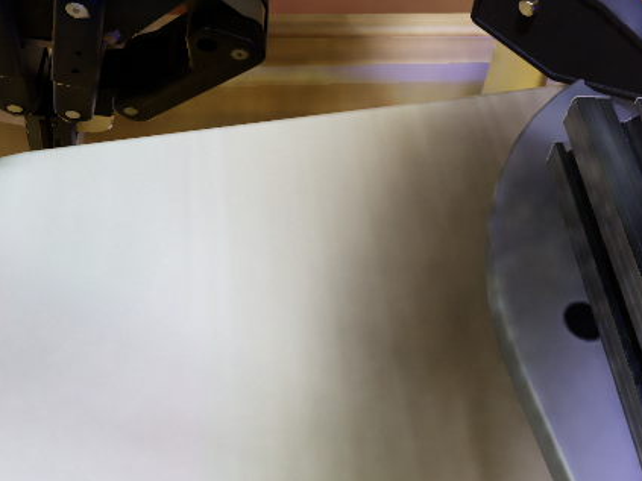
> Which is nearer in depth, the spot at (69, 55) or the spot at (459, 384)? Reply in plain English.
The spot at (459, 384), by the look of it.
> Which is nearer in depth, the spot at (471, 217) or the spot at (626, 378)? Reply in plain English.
The spot at (626, 378), by the look of it.
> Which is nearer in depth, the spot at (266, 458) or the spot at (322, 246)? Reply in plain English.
The spot at (266, 458), by the look of it.
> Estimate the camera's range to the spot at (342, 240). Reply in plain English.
Close to 0.19 m.
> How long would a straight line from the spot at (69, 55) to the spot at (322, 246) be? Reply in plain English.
It's about 0.09 m.
